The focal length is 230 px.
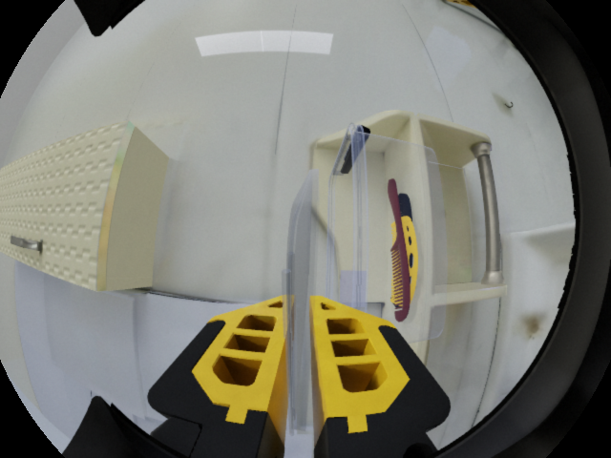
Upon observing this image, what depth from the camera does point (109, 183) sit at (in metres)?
0.173

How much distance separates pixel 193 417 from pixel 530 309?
46.6 cm

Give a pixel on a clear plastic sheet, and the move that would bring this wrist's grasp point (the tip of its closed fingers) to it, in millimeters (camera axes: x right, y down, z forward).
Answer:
(305, 260), offset (2, -24, -41)

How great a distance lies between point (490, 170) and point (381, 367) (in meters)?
0.293

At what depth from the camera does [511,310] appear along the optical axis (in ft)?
0.841

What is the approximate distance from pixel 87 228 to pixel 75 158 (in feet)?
0.355

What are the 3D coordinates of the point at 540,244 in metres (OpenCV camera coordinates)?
(0.374, 0.025, 0.225)

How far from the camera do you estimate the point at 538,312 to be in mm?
223

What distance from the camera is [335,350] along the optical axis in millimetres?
61

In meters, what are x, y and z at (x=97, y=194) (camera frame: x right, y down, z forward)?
(-0.220, -0.037, 0.170)

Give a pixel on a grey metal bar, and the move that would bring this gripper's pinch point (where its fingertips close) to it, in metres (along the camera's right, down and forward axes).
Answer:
[491, 278], offset (0.216, 0.025, 0.104)

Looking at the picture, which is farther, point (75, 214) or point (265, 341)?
point (75, 214)

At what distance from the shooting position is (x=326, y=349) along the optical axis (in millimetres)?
53

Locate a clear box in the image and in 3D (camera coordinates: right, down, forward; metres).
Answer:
[386, 187], at (0.055, -0.028, 0.147)

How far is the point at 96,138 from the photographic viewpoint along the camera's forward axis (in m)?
0.180

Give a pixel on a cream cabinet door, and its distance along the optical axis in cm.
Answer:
(70, 243), 16.0 cm

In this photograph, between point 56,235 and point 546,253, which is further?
point 546,253

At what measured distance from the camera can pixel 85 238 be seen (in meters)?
0.162

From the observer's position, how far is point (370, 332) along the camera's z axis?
0.061 meters

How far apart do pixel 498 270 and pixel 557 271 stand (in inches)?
6.93

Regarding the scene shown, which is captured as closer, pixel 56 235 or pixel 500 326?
pixel 56 235
